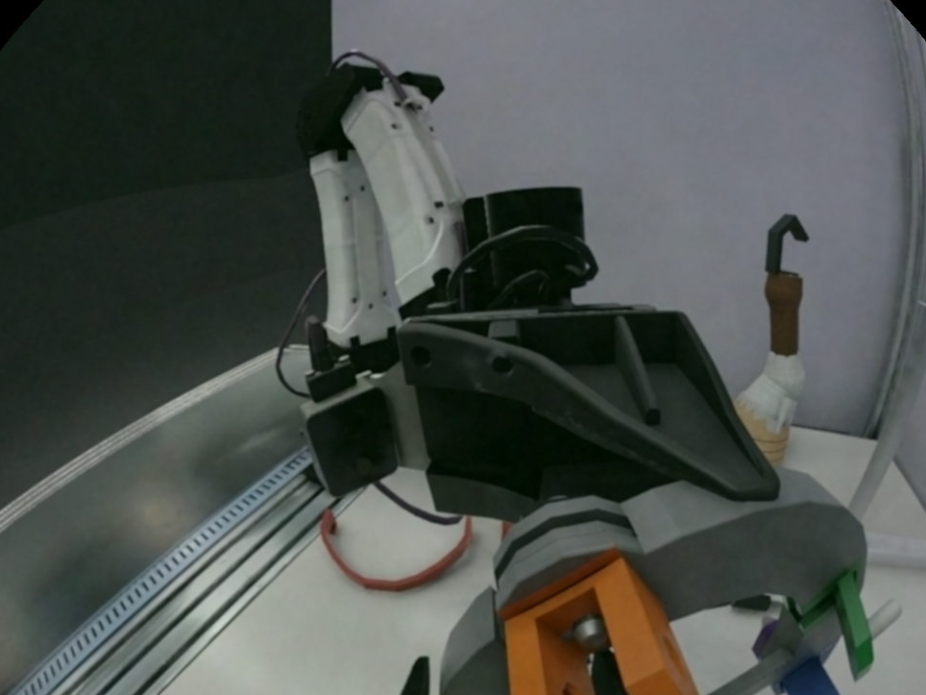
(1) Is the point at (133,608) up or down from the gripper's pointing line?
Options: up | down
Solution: down
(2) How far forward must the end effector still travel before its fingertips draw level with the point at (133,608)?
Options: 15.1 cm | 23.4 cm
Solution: 15.1 cm
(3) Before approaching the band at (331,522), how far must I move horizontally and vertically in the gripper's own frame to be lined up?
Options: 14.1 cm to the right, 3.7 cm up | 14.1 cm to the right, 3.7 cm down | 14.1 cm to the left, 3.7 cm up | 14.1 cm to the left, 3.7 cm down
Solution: 14.1 cm to the left, 3.7 cm down
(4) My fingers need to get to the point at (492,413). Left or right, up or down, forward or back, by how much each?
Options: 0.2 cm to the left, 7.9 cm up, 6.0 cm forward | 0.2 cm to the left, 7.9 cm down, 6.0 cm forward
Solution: 0.2 cm to the left, 7.9 cm up, 6.0 cm forward
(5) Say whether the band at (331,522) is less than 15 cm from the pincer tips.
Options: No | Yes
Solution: No
